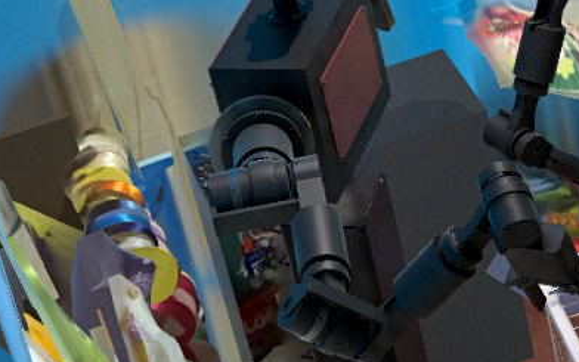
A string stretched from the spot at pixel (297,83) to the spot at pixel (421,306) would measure 66 centimetres.
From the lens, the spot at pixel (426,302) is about 304 centimetres away.
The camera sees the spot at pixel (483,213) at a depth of 296 centimetres.
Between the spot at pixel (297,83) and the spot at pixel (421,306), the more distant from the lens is the spot at pixel (297,83).
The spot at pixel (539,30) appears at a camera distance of 379 centimetres.
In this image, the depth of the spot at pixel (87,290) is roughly 391 centimetres.
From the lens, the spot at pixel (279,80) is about 361 centimetres away.
